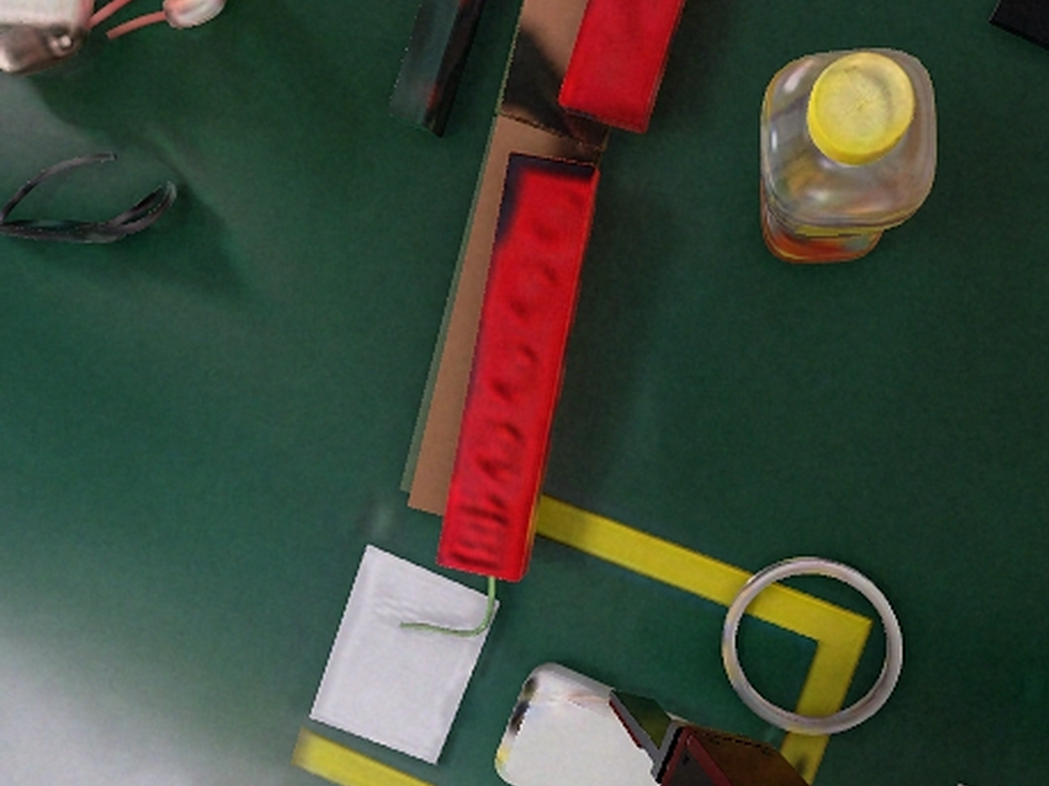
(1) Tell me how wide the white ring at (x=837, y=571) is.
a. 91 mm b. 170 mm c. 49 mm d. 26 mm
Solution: a
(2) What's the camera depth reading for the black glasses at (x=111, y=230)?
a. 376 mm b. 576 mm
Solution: b
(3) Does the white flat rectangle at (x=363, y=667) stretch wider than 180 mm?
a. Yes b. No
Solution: b
